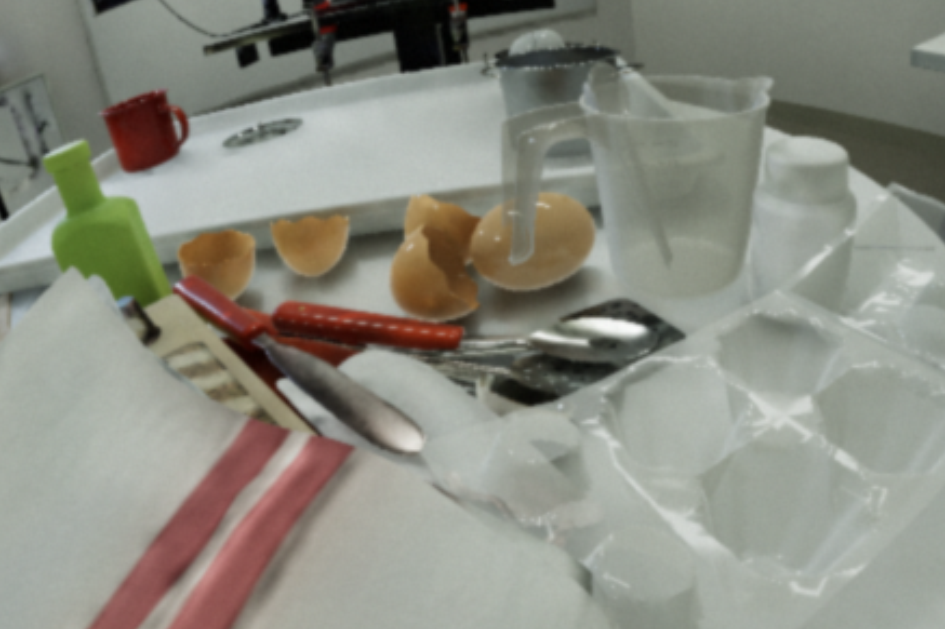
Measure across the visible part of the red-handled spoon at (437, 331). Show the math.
Real size ≈ 16.5 cm
Endpoints: (272, 322), (657, 343)
Apparent size = √((657 − 272)² + (343 − 322)²) = 386 px
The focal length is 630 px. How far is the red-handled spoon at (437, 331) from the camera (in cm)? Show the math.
Distance = focal length × real size / apparent size = 630 × 16.5 / 386 = 26.9 cm
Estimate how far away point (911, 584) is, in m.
0.128
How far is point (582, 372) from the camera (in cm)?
23.4
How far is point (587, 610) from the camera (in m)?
0.097
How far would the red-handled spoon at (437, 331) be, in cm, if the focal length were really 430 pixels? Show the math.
Distance = focal length × real size / apparent size = 430 × 16.5 / 386 = 18.4 cm
